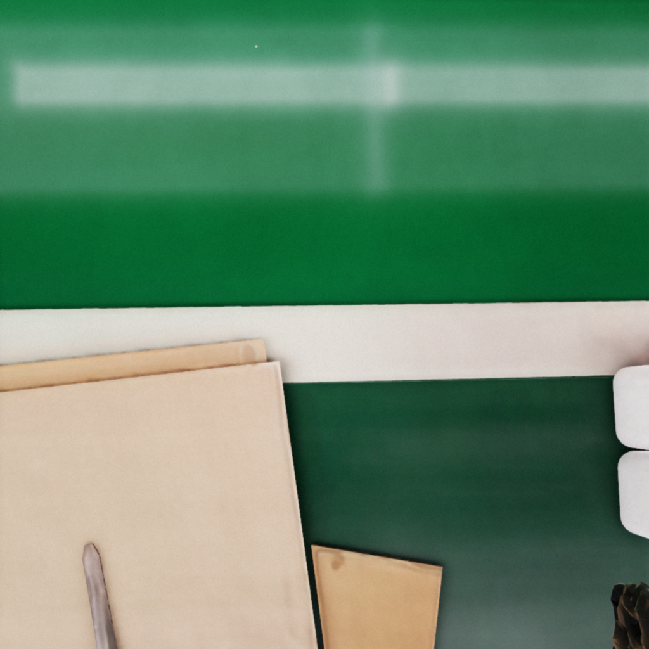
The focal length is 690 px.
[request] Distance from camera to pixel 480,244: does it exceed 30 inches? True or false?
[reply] false
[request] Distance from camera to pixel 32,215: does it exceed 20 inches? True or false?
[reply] false
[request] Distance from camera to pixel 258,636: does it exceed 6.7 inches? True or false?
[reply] true
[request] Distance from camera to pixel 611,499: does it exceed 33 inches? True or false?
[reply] false
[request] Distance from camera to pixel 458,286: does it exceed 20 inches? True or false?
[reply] false
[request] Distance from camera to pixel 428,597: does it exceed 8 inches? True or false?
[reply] true
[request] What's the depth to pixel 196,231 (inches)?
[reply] 15.5
